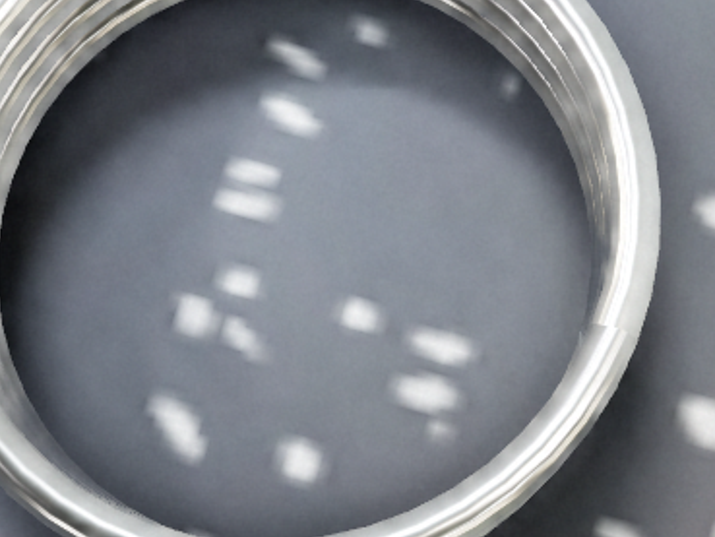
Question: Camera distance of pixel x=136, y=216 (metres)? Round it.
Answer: ~0.12 m.

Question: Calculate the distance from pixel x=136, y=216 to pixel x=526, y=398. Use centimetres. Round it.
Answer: ~4 cm.

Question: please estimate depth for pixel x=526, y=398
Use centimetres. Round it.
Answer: ~12 cm.

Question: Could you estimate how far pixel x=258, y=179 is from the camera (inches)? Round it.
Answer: ~5 in.

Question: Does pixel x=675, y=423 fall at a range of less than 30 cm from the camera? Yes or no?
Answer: Yes.

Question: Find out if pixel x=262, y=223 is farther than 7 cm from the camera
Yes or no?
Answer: Yes.

